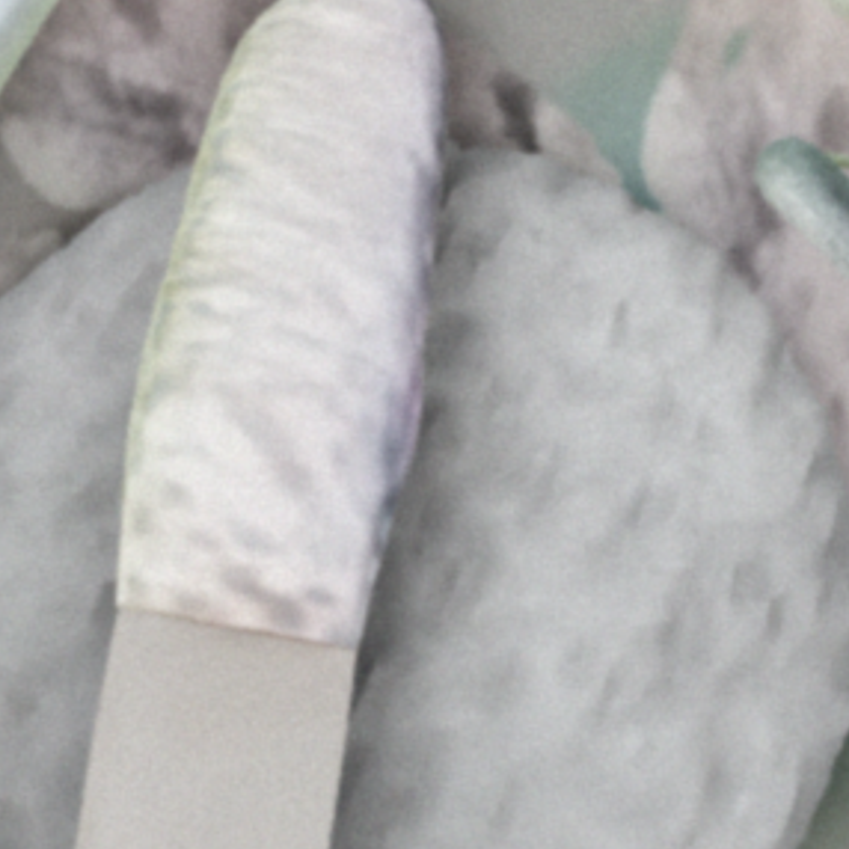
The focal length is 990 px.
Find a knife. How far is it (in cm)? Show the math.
Pixel: (227, 434)
Edge pixels: (119, 564), (367, 605)
Apparent span = √((367 - 119)² + (605 - 564)²) = 251 px
Physical span ≈ 1.8 cm
Depth = focal length × physical span / apparent span = 990 × 1.8 / 251 = 7.1 cm
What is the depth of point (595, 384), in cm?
9.6
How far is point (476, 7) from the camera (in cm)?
9.7
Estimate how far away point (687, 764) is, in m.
0.081
